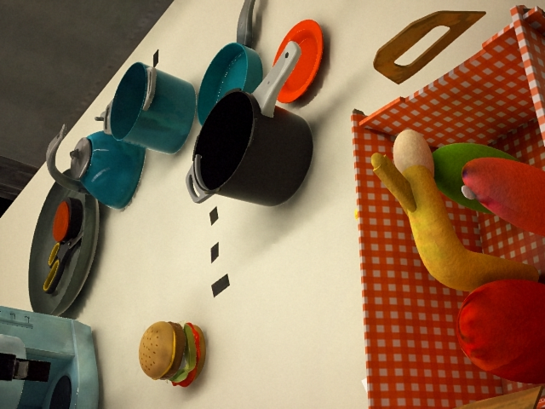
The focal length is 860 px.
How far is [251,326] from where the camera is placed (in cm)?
93.2

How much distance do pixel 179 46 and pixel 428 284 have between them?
74.8 centimetres

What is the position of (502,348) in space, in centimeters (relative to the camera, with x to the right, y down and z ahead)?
(14.2, 8.9, 53.1)

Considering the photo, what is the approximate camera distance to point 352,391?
0.766 m

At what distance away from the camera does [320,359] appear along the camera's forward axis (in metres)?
0.817

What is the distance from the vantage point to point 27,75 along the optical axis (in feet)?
6.278

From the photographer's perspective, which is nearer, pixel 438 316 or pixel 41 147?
pixel 438 316

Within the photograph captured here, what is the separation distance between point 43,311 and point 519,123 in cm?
100.7

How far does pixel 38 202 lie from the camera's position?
168.6 cm

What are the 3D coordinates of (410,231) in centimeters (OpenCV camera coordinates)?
(10.6, 2.1, 65.7)

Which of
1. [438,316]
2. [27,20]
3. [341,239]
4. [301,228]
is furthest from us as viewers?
[27,20]

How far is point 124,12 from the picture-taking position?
1.755m

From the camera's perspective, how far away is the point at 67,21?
5.805 ft

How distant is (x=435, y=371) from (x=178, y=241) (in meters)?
0.575

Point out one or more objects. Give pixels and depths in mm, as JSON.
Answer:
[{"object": "red fruit", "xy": [488, 182], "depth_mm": 547}, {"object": "teal pot", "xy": [138, 100], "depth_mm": 1240}, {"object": "toy hamburger", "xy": [166, 351], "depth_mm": 974}, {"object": "teal kettle", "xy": [108, 163], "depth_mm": 1269}, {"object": "black pot", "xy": [252, 150], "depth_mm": 862}]

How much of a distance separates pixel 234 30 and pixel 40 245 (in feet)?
2.035

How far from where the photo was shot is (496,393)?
24.37 inches

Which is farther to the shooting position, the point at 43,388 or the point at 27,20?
the point at 27,20
